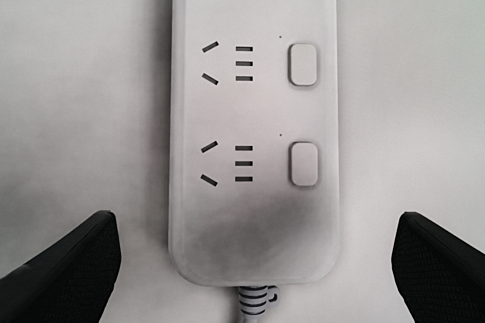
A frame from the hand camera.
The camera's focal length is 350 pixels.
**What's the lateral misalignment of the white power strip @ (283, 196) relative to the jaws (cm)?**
Right: 1.2 cm

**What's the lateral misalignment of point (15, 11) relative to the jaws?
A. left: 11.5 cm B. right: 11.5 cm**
A

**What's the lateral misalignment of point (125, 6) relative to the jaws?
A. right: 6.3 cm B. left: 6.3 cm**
B

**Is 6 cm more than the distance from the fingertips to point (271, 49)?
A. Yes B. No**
B

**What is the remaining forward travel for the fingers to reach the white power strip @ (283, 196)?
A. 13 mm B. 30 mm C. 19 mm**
B

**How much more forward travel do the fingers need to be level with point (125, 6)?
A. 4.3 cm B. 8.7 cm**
B

